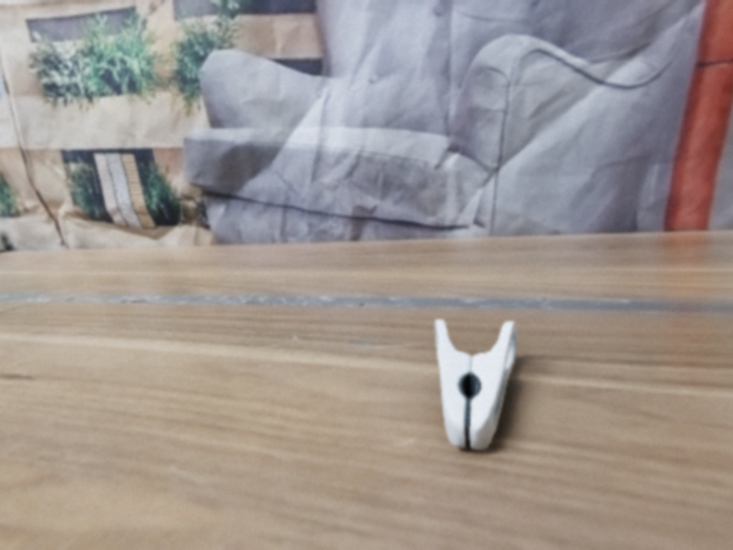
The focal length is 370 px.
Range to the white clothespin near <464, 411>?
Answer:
11.3 centimeters
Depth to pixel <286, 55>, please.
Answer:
50.5 centimeters
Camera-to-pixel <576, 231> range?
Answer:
44.1 centimeters
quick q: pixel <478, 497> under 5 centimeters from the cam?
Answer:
no
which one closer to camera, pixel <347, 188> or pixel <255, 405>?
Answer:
pixel <255, 405>
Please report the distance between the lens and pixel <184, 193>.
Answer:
58.4 centimeters
